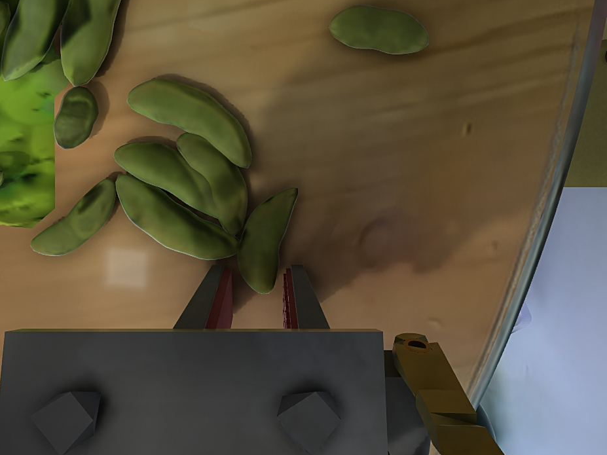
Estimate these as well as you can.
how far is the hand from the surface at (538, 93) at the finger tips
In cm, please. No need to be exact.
approximately 12 cm
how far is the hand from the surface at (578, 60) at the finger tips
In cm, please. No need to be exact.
approximately 14 cm
